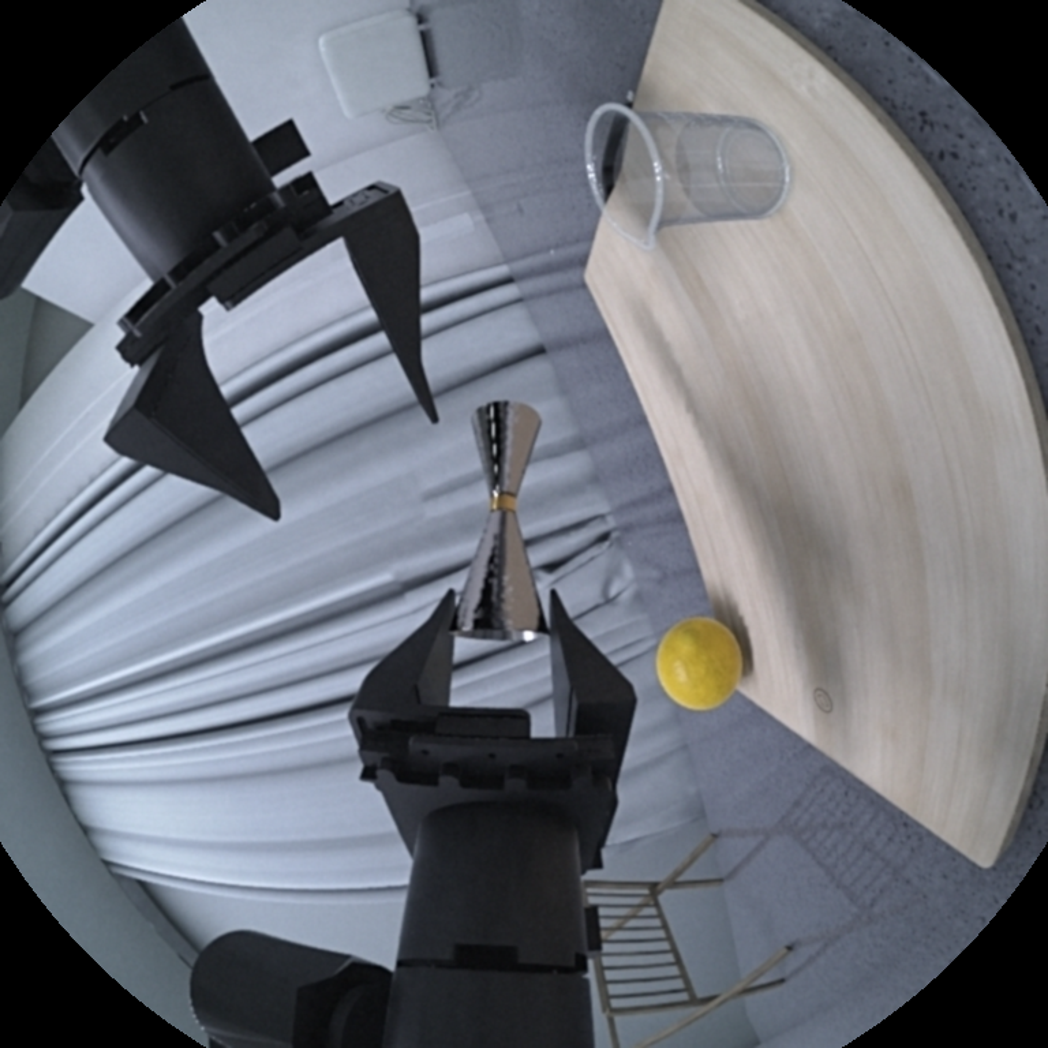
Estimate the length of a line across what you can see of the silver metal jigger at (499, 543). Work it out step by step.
Real size ≈ 12.1 cm
Edge pixels: (499, 401), (499, 641)
Size in pixels = 641 - 401 = 240 px
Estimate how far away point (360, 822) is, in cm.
62.8
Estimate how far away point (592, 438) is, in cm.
59.3
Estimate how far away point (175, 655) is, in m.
0.64
